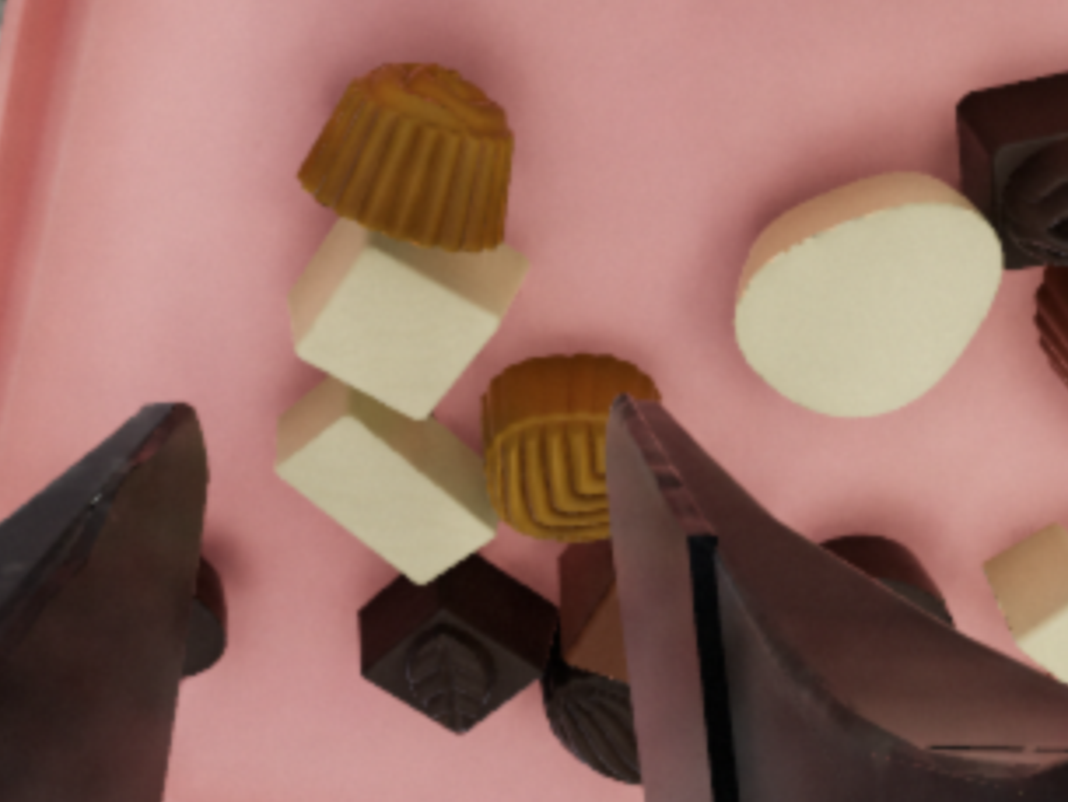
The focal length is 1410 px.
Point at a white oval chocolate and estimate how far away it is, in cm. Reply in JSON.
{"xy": [817, 330], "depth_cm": 19.6}
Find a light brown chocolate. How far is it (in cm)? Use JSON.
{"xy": [400, 169], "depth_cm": 17.8}
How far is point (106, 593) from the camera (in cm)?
11.4
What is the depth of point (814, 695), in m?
0.078
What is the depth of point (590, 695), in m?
0.242
